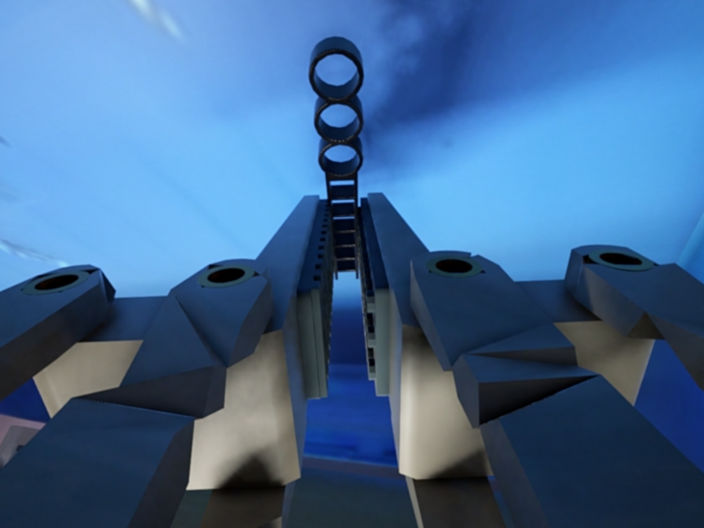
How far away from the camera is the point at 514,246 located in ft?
0.478

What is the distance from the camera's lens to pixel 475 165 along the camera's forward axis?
114 millimetres

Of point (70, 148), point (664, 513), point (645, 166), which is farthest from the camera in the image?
point (70, 148)

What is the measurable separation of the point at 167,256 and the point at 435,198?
0.136 metres

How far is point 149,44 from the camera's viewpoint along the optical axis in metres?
0.095

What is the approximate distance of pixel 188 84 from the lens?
0.104 metres

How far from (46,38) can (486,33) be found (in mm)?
108

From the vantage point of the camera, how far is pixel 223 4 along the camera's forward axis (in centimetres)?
8.5

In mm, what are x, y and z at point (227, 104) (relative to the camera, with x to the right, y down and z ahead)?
(-35, -45, 107)

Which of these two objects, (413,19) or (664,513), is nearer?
(664,513)

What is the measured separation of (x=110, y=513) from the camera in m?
0.018

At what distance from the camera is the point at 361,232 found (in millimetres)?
80

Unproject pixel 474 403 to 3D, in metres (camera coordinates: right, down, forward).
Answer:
(0.008, 0.009, 0.026)

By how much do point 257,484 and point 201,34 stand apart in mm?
96

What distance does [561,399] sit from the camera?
2.3 cm

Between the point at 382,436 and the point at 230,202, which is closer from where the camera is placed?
the point at 230,202

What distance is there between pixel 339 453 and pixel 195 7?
12.12 inches

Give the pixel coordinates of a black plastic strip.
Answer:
(345, 257)
